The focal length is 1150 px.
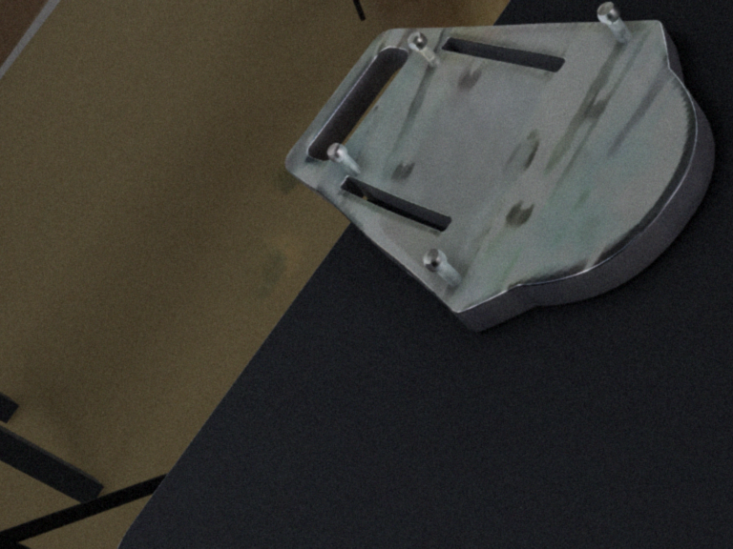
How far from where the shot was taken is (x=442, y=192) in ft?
2.078

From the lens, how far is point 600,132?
1.921 feet

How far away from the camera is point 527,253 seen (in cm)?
57.1

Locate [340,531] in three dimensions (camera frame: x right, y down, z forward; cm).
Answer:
(-1.3, 12.8, 57.6)

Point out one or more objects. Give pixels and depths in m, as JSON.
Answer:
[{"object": "slotted plate", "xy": [577, 111], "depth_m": 0.604}]

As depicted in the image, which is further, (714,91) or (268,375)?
(268,375)

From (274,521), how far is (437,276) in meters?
0.155

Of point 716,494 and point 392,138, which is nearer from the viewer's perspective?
point 716,494

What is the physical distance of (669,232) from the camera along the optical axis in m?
0.543

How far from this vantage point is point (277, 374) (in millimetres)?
667

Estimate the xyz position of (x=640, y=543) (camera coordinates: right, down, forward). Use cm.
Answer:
(11.3, 11.1, 47.7)

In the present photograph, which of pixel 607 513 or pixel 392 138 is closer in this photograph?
pixel 607 513

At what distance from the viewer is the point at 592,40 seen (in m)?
0.627

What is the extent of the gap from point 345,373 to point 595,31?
0.759ft

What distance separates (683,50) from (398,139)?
0.169m

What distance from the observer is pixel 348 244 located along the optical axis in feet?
2.269

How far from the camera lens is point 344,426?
613 millimetres

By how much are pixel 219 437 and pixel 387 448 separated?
0.125 metres
